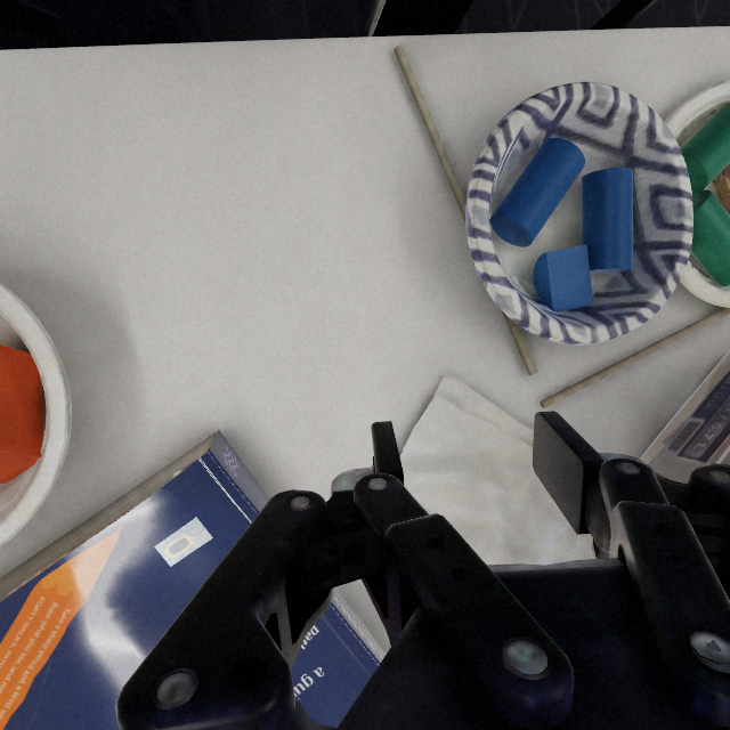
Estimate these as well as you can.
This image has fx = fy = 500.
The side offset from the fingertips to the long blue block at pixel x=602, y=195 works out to 0.117 metres right.
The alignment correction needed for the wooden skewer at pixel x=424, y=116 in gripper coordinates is 0.009 metres right and 0.126 metres up.
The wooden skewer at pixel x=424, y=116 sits 0.222 metres from the gripper's fingertips.
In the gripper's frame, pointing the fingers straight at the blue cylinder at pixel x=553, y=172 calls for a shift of 0.082 metres right and 0.094 metres up.
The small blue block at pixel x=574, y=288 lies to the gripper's right.
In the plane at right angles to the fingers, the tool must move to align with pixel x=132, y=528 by 0.147 metres left and 0.079 metres down.
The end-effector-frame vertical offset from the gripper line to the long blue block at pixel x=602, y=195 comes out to 0.081 metres up.
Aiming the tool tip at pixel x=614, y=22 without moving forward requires 0.156 metres right and 0.203 metres up.
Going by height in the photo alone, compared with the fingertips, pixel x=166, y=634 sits lower.
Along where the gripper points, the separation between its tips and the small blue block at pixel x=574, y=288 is 0.158 metres.
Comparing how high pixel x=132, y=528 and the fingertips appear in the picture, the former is lower.
